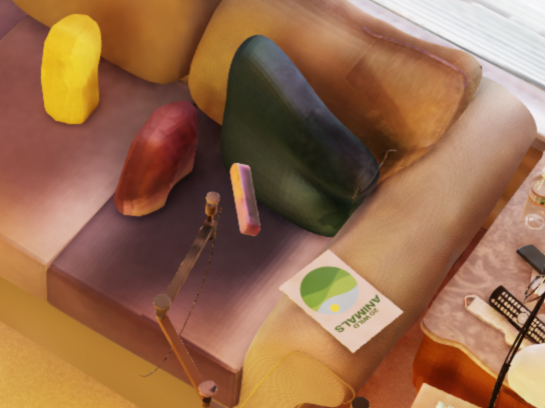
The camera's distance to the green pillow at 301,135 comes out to 4.43 m.
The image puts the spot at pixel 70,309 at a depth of 4.70 m.
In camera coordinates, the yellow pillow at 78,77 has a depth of 4.73 m.
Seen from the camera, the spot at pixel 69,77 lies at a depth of 4.72 m.
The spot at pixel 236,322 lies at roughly 4.57 m from the camera.
